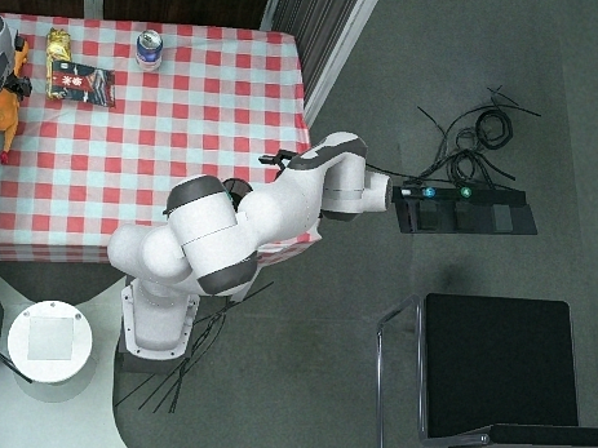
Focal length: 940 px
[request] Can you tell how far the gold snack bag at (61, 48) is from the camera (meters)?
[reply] Its depth is about 2.42m.
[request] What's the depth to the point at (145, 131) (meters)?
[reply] 2.42m or so.
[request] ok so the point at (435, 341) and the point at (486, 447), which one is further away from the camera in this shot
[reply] That's the point at (435, 341).
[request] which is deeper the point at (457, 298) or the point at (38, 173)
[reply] The point at (457, 298) is deeper.
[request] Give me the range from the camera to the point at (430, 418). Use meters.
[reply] The depth is 2.60m.
